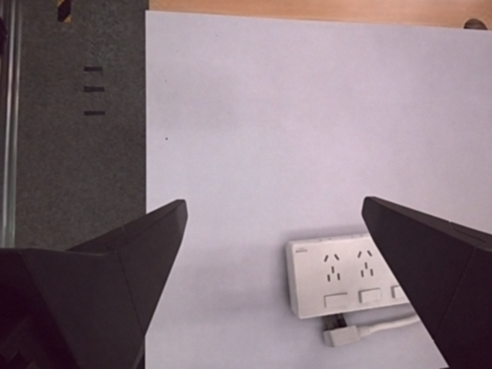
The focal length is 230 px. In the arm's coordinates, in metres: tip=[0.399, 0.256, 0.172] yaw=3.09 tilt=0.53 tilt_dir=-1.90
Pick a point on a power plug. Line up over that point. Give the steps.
Power plug: pixel (345, 331)
Going straight down, the gripper lands at: (238, 208)
Gap right in the picture: about 0.119 m
Gap up in the picture: about -0.141 m
Picture right, in the arm's axes = (cos(yaw), sin(yaw)) = (cos(3.09), sin(3.09)) = (-0.999, 0.052)
Picture up, in the arm's axes = (-sin(yaw), cos(yaw)) = (-0.052, -0.999)
Move = gap right * picture right + gap up * picture up = 0.119 * (-0.999, 0.052) + (-0.141) * (-0.052, -0.999) = (-0.112, 0.147) m
Goal = tip + move = (0.399, 0.256) + (-0.112, 0.147) = (0.287, 0.403) m
Length of the move = sqrt((-0.112)^2 + 0.147^2) = 0.185 m
Already lined up (within 0.02 m)? 0.185 >= 0.02, so no
